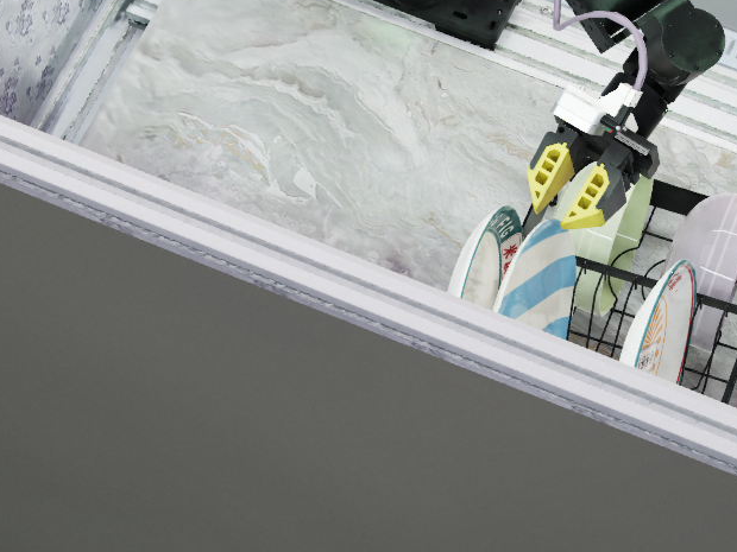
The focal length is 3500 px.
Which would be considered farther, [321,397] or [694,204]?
[694,204]

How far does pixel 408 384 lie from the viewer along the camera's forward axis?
236.4 centimetres

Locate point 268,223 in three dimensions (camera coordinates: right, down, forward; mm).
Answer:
(-69, -36, 2396)

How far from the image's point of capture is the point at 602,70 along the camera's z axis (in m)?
3.55

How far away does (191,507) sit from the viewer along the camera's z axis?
9.106 feet

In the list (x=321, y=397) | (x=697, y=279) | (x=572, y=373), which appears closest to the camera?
(x=572, y=373)

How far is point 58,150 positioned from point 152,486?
0.46 m

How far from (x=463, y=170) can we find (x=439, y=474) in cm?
105.5

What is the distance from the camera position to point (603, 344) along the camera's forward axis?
340.9 centimetres

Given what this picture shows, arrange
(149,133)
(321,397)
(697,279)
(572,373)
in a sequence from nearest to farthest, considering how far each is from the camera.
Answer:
1. (572,373)
2. (321,397)
3. (697,279)
4. (149,133)

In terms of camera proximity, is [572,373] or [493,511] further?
[493,511]

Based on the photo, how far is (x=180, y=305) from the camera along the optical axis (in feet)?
7.95

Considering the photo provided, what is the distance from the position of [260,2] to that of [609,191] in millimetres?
681

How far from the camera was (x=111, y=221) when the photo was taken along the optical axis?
2.39 meters

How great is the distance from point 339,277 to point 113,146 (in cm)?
122.5

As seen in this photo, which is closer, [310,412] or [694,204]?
[310,412]

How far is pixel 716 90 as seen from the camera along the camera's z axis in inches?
139.16

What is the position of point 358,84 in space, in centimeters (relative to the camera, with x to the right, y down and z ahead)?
(-1.0, -19.4, 355.6)

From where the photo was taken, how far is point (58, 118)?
3.61 metres

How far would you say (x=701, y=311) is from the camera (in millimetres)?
3274

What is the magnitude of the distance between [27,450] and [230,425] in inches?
12.16

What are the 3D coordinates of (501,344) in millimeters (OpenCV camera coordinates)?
(88, 46, 2315)

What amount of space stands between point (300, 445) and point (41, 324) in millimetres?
211
